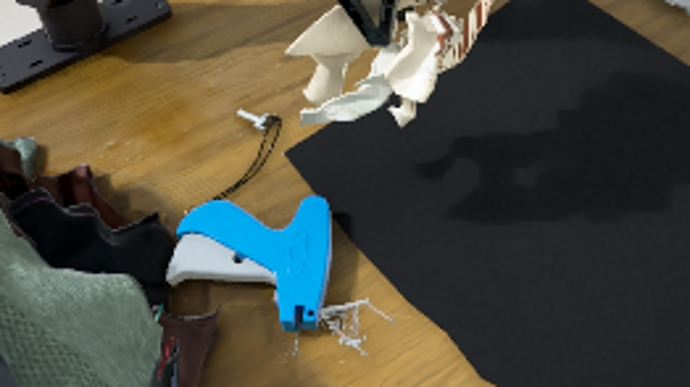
Q: Judging from the image, how far is the flat black cloth at (607, 256) from the cream printed cloth at (417, 67)?
A: Roughly 21.0 cm.
Q: In the actual world, the blue tagging gun at (235, 232) is how far from pixel (64, 335)?
A: Roughly 21.9 cm.
Q: Which is the more distant of the flat black cloth at (607, 256) and the cream printed cloth at (417, 67)?
A: The flat black cloth.
Q: which one closer to camera, pixel (240, 96) or the blue tagging gun at (235, 232)?
A: The blue tagging gun at (235, 232).
Q: how far away is pixel (135, 9) from the camera in this shot
A: Roughly 76.4 cm.
Q: Hey, which is nearer the camera, pixel (140, 222) or pixel (467, 1)?
A: Pixel (140, 222).
Q: 80 cm — is pixel (64, 335) closer than that to the camera? (yes/no)
A: Yes.
